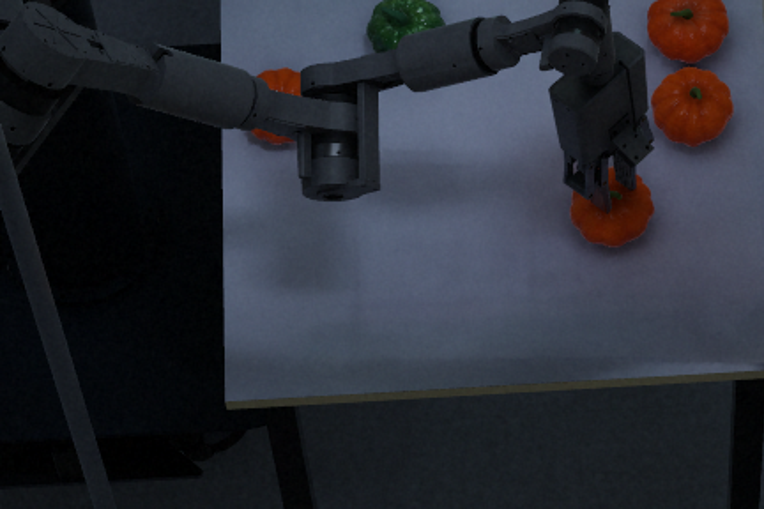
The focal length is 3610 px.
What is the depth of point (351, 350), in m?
3.66
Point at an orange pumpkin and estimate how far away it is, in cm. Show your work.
Position in the image: (697, 103)
Endpoints: (663, 78), (719, 134)
Span in the image = √((719 - 663)² + (134 - 78)²) = 79 px
Actual span ≈ 8.4 cm
Distance from the camera = focal length × actual span / span in the image = 3610 × 8.4 / 79 = 383.8 cm
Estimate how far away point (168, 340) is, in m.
4.22
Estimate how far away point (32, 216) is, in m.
4.11
